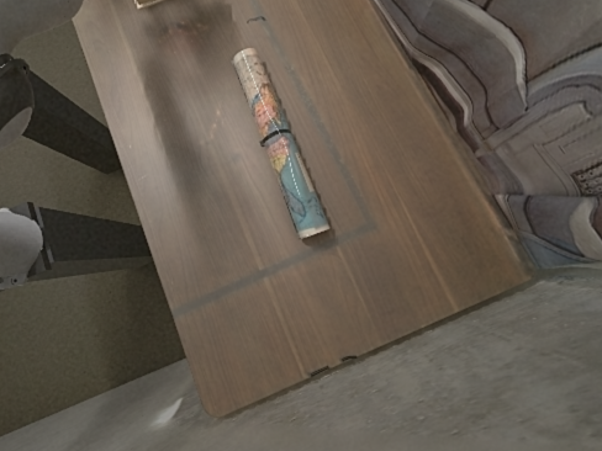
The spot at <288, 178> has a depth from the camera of 29 inches.
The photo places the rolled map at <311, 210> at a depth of 29 inches.
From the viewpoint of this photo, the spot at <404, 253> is 32 inches away.
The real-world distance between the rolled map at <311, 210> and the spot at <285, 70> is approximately 14 inches.
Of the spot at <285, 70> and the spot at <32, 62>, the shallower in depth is the spot at <285, 70>.
